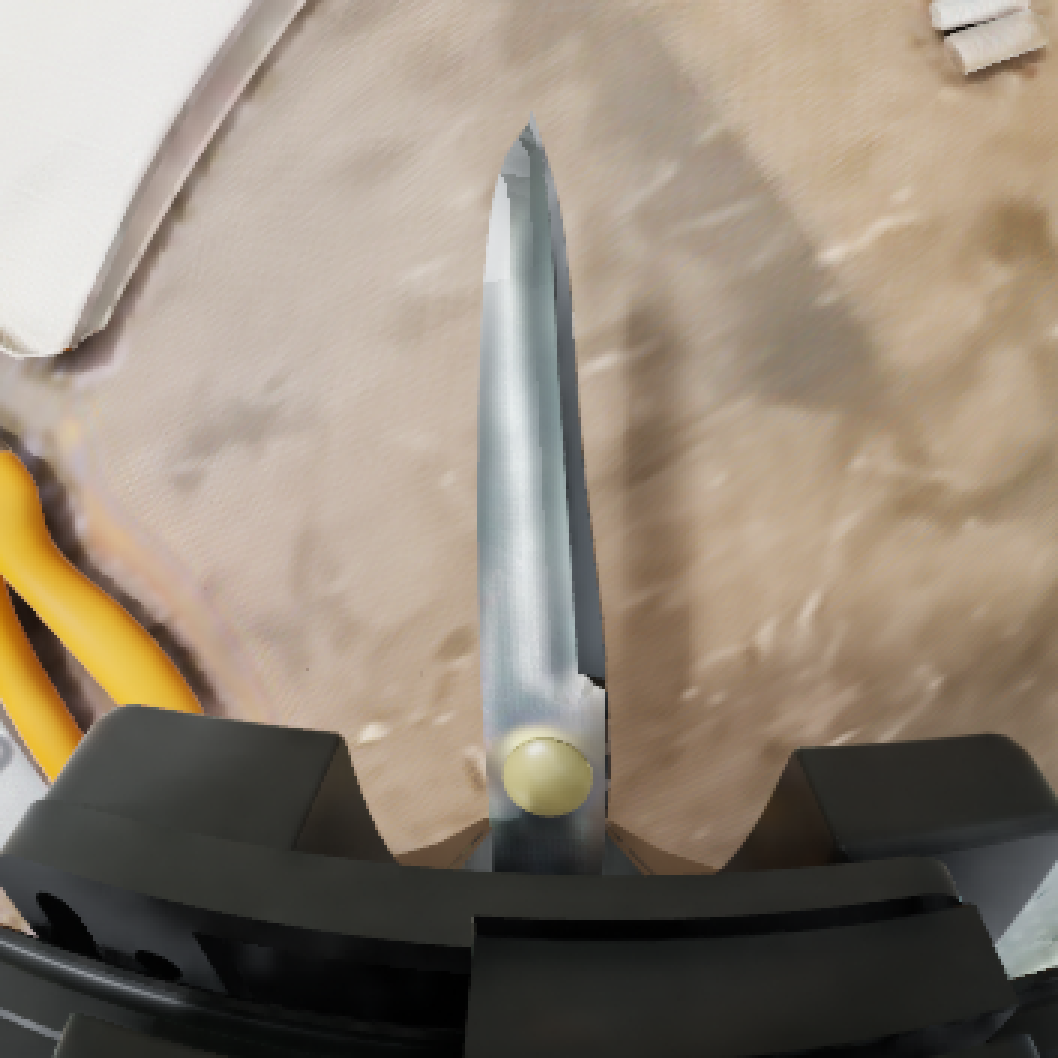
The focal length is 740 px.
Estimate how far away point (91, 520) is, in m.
0.178
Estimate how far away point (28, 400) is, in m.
0.173
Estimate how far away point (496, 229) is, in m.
0.121
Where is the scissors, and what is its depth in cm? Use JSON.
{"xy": [523, 412], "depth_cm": 12.4}
